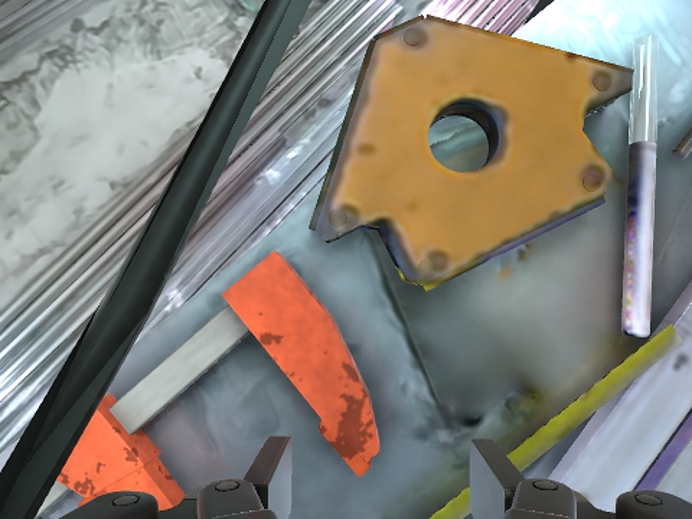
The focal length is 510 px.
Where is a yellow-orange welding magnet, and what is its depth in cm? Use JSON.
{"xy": [414, 203], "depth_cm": 20.6}
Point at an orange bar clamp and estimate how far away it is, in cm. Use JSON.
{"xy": [105, 463], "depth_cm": 19.7}
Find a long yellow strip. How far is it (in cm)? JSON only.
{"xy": [617, 382], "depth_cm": 21.0}
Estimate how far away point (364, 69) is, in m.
0.21
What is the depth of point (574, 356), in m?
0.22
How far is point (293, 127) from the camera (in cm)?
108.5
